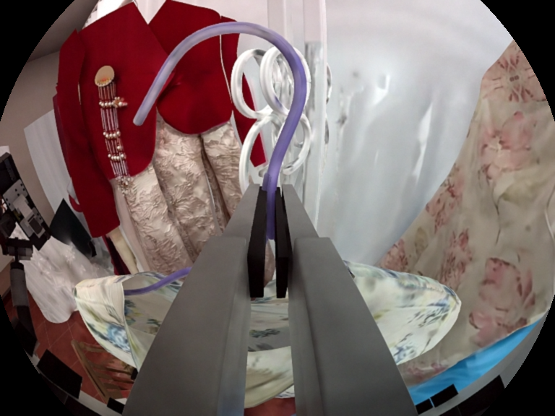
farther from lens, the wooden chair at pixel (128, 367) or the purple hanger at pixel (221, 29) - The wooden chair.
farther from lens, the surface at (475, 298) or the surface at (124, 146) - The surface at (124, 146).
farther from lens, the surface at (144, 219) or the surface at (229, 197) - The surface at (229, 197).
